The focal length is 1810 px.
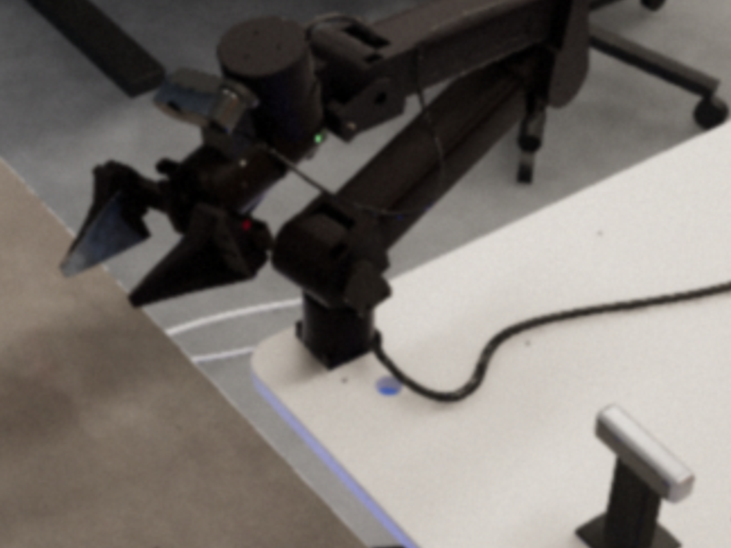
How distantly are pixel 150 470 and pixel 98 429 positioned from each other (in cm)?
6.1

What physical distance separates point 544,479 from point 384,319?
22.0 cm

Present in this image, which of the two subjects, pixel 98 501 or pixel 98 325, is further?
pixel 98 325

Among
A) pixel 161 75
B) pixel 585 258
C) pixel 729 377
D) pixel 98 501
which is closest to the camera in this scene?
pixel 98 501

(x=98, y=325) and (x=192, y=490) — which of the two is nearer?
(x=192, y=490)

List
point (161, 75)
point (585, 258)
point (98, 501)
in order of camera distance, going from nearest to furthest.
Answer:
point (98, 501), point (585, 258), point (161, 75)

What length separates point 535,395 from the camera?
1.51m

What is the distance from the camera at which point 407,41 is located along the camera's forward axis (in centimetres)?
137.5

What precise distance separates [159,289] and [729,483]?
503mm

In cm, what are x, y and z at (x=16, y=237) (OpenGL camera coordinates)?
(-30.9, 3.3, -163.6)

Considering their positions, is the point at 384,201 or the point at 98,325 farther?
the point at 98,325

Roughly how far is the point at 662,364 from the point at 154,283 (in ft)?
1.67

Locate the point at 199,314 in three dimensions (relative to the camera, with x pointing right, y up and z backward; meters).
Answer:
(-0.241, -0.059, -2.674)

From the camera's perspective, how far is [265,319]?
2.67 meters

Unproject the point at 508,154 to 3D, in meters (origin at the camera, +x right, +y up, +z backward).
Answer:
(0.236, 0.197, -2.985)

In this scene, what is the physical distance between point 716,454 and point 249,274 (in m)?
0.45

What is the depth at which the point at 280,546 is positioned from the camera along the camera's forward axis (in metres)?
1.39

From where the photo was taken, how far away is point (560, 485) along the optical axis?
144.1 cm

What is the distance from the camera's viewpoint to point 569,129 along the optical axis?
9.980ft

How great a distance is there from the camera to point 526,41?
1.49 metres

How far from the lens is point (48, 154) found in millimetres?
2937

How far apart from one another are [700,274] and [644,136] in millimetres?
1430

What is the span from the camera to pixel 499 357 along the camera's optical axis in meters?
1.55
